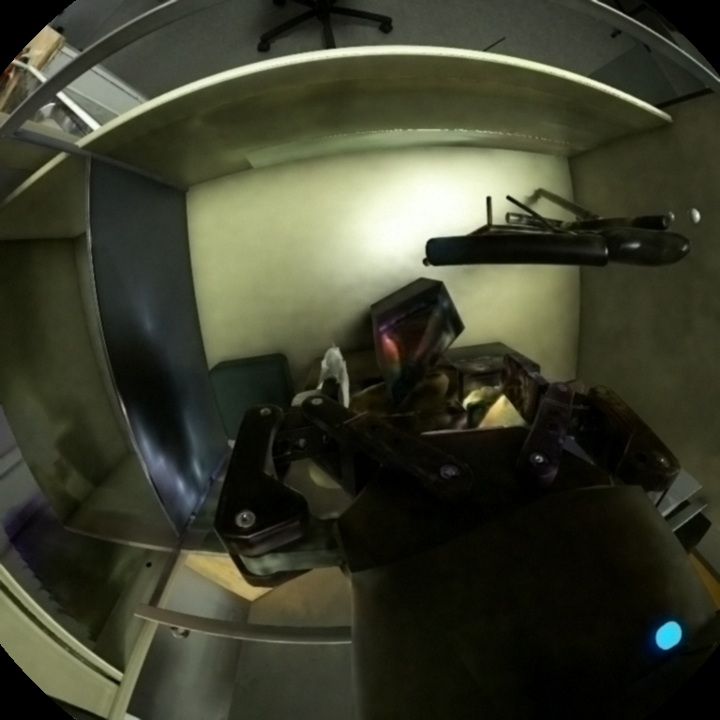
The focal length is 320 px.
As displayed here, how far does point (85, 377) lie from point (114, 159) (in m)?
0.287

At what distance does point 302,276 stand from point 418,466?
0.274m

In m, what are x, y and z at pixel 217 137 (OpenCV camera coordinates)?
(-0.110, -0.171, 0.183)

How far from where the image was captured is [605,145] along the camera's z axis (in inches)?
8.11

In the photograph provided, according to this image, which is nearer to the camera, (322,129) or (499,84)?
(499,84)

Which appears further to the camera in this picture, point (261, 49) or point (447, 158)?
point (261, 49)

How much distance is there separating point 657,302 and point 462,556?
324mm

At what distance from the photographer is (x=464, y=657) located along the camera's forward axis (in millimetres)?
24

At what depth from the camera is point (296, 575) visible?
0.238 ft

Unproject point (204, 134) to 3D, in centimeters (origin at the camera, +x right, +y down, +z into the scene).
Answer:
(-11.5, -16.7, 17.2)

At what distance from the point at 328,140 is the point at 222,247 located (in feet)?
0.507

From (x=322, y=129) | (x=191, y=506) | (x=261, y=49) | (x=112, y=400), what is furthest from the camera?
(x=261, y=49)

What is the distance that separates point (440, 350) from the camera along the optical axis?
0.759ft

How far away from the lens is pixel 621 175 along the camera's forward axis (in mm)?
202

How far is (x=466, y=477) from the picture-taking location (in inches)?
2.75

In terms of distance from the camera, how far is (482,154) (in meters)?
0.277

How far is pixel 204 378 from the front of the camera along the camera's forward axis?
1.068 feet
